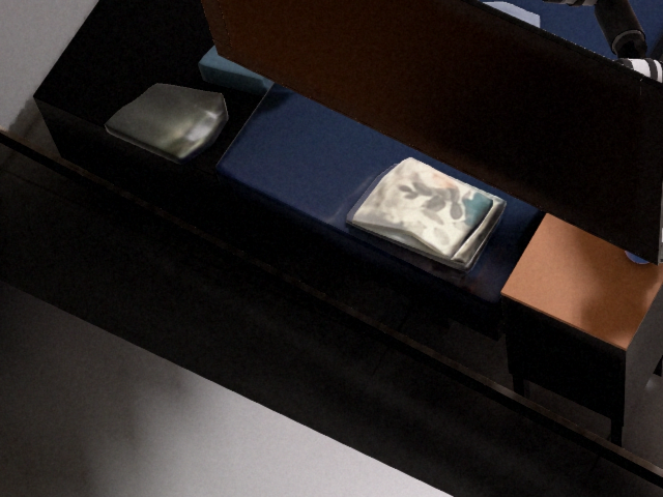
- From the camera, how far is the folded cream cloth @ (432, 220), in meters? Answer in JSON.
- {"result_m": 4.4}
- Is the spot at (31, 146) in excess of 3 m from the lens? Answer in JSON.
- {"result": true}
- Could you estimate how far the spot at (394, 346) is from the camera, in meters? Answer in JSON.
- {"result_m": 4.8}
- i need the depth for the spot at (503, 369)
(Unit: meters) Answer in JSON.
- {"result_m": 4.8}
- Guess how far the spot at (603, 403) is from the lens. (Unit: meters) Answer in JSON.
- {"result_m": 4.4}
